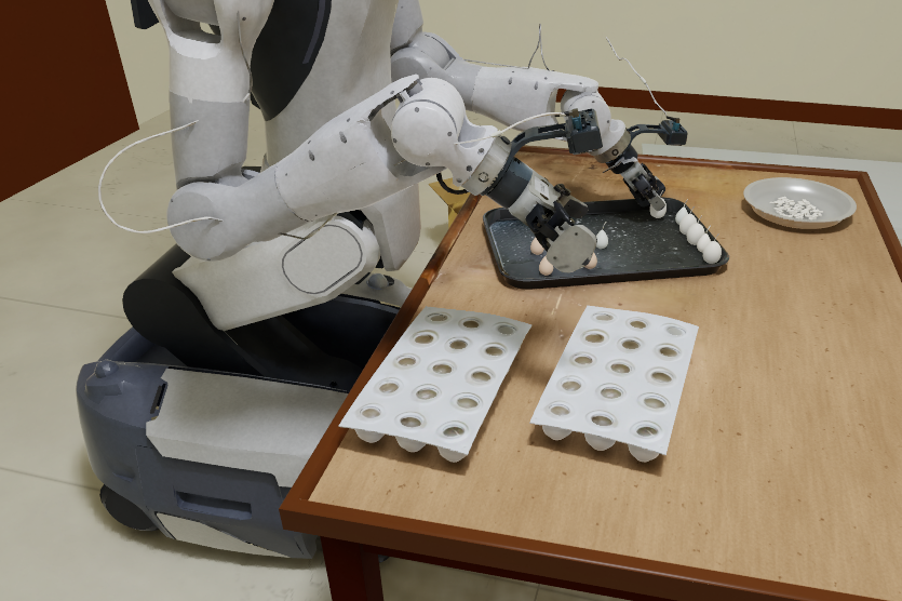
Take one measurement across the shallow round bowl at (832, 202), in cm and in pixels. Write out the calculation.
Physical span: about 20.5 cm
Edges: (744, 196), (855, 210)
Apparent span = sqrt((855 - 744)^2 + (210 - 196)^2) = 112 px
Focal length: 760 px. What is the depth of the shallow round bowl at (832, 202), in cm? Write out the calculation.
Depth = focal length * physical span / apparent span = 760 * 20.5 / 112 = 139.1 cm
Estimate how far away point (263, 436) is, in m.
1.286
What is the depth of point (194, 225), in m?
0.947
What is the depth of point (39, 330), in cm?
214.8
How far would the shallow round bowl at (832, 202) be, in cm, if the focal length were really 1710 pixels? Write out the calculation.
Depth = focal length * physical span / apparent span = 1710 * 20.5 / 112 = 313.0 cm
